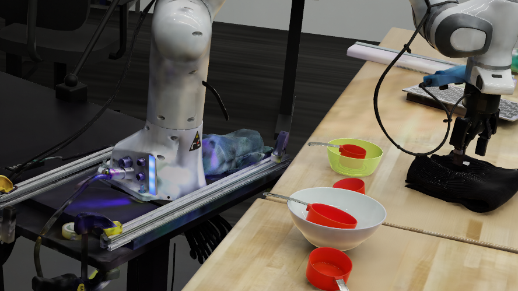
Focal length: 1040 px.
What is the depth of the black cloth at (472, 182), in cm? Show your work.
True size: about 21.9 cm
Opposite edges: (409, 167), (515, 193)
Size in pixels = sqrt((515 - 409)^2 + (193 - 167)^2) = 109 px
Distance = focal length * true size / size in pixels = 1040 * 21.9 / 109 = 209.0 cm
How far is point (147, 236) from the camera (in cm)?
189.0
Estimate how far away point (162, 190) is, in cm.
200.7
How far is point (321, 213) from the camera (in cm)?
184.6
